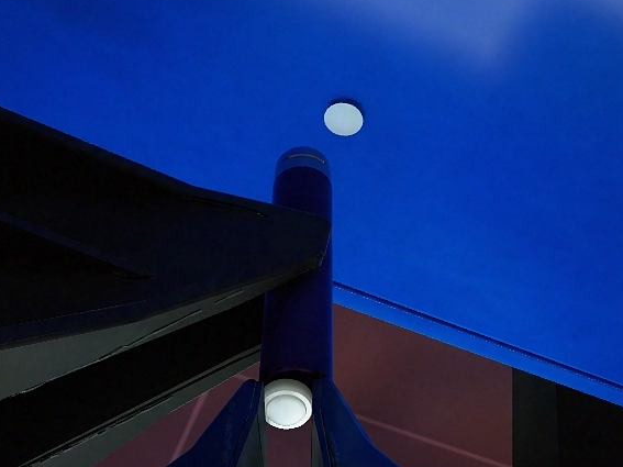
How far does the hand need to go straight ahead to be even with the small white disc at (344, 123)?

132 mm

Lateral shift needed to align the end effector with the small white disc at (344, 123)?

15 mm to the right

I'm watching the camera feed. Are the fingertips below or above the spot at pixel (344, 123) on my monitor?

below

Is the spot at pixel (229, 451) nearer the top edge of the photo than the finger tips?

no

